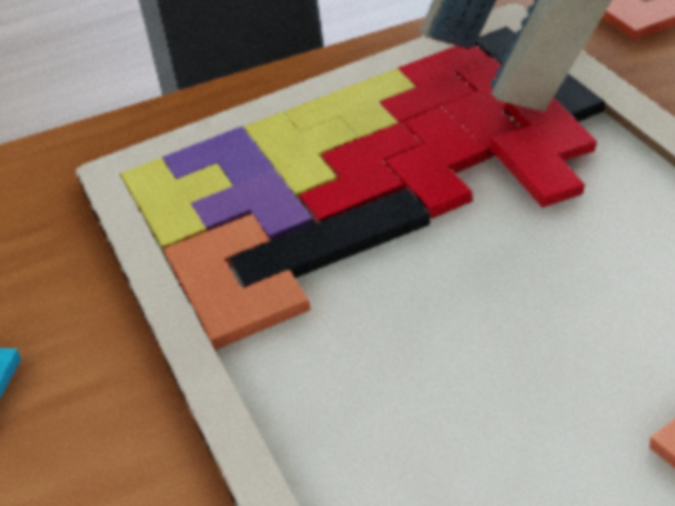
What distance is the red zigzag block at x=415, y=101 from the camera at? Reply in plain English. -> The distance between the camera and the red zigzag block at x=415, y=101 comes out to 37.7 cm.
How far from the camera would you say the purple block at x=274, y=193 is? Reply in plain English. -> The distance between the lens and the purple block at x=274, y=193 is 35.0 cm.
camera to pixel x=37, y=238 distance pls
Reply in plain English. -> Pixel x=37, y=238 has a depth from the camera of 36.1 cm.
how far is it the red zigzag block at x=415, y=101 to the purple block at x=274, y=193
Reply in plain English. -> The 3D distance between the red zigzag block at x=415, y=101 and the purple block at x=274, y=193 comes to 6.3 cm.
Straight-line distance, pixel x=567, y=122 to pixel x=101, y=484? Reply in plain English. -> The distance of pixel x=567, y=122 from pixel x=101, y=484 is about 18.1 cm.
How far back from the lens is pixel x=33, y=326? Reply in plain English. -> The camera is separated from pixel x=33, y=326 by 33.0 cm.
Between pixel x=101, y=484 and pixel x=101, y=303, which is nearer the lens? Reply in plain English. -> When pixel x=101, y=303 and pixel x=101, y=484 are compared by distance to the camera, the closer is pixel x=101, y=484.
